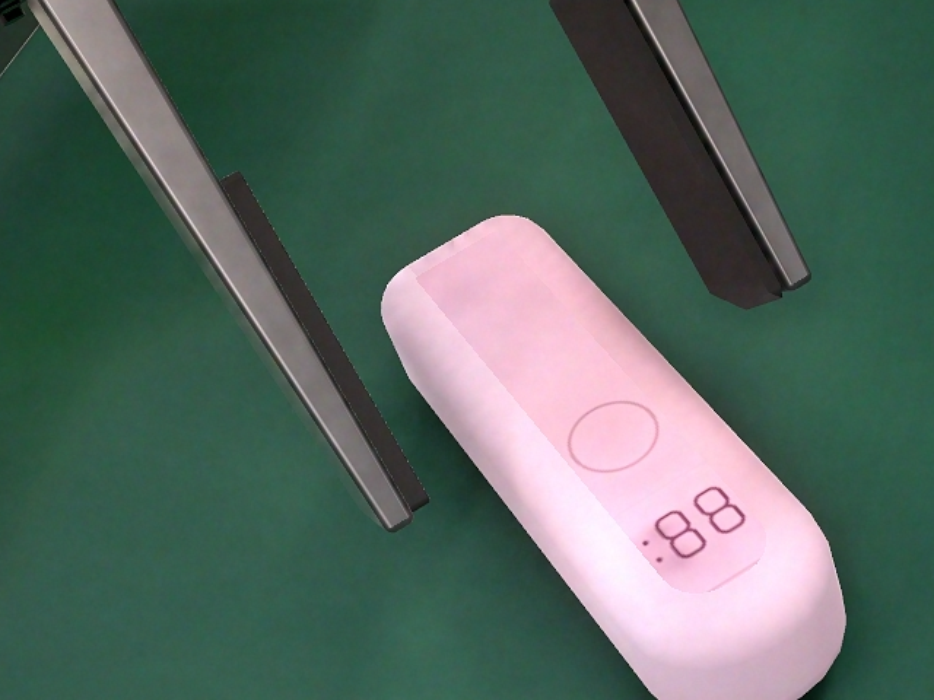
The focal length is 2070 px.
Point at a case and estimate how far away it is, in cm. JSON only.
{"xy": [628, 534], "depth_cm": 27.6}
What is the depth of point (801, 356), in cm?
32.3
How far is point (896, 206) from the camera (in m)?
0.340
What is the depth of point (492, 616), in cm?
30.6
